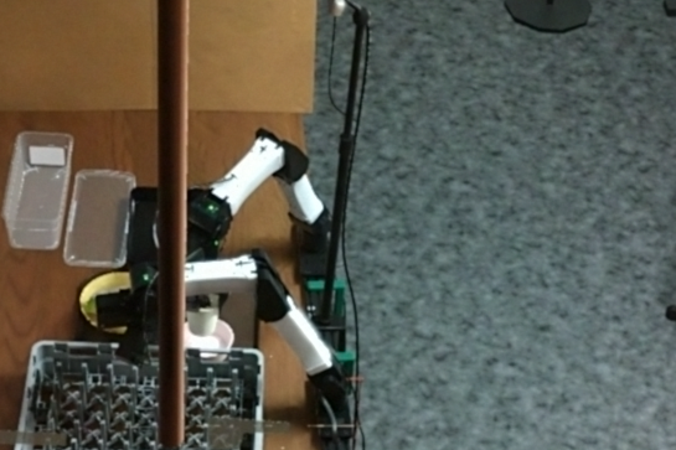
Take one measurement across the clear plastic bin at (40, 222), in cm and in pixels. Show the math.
Actual size ≈ 14.5 cm
Edge pixels: (7, 185), (66, 194)
Size in pixels = sqrt((66 - 7)^2 + (194 - 185)^2) = 60 px
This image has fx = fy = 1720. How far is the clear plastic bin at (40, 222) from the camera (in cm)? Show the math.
Distance = focal length * actual size / size in pixels = 1720 * 14.5 / 60 = 415.7 cm
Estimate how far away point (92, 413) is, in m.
3.634
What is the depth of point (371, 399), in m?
4.792
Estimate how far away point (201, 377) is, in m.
3.759
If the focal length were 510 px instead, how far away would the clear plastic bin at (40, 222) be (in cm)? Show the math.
Distance = focal length * actual size / size in pixels = 510 * 14.5 / 60 = 123.2 cm
